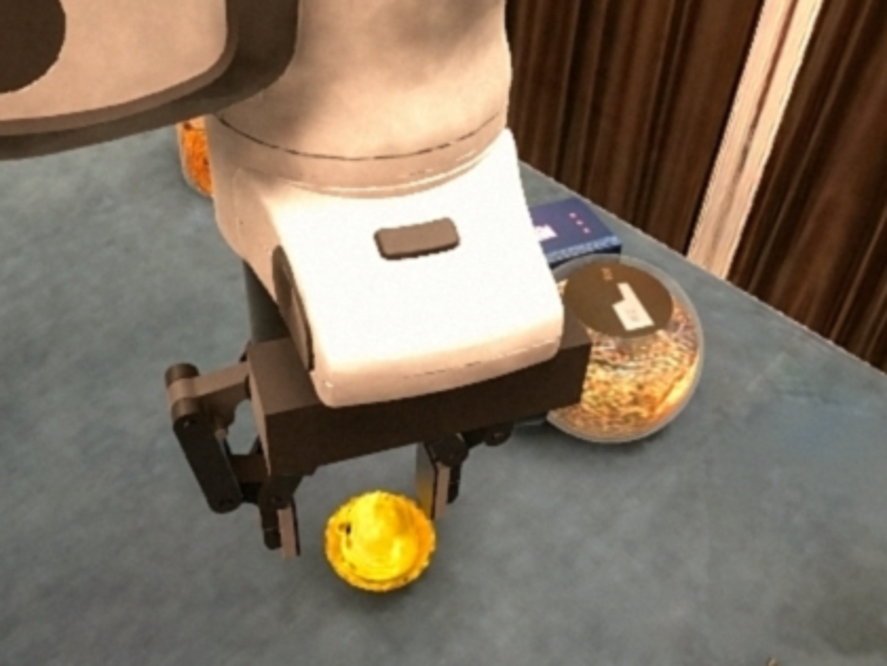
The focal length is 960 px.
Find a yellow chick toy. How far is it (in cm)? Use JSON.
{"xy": [364, 535], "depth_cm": 41.1}
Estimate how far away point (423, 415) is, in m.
0.256
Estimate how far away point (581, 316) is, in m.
0.467
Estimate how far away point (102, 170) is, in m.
0.662
